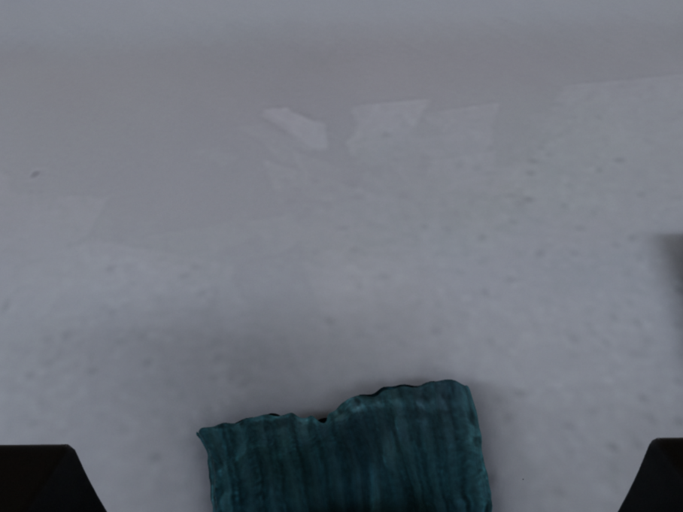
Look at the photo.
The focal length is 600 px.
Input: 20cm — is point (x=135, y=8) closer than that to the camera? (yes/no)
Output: no
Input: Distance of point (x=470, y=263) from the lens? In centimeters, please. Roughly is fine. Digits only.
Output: 25
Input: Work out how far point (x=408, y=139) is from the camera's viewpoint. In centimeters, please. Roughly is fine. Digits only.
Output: 30
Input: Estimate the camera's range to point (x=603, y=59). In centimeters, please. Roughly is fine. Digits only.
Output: 35
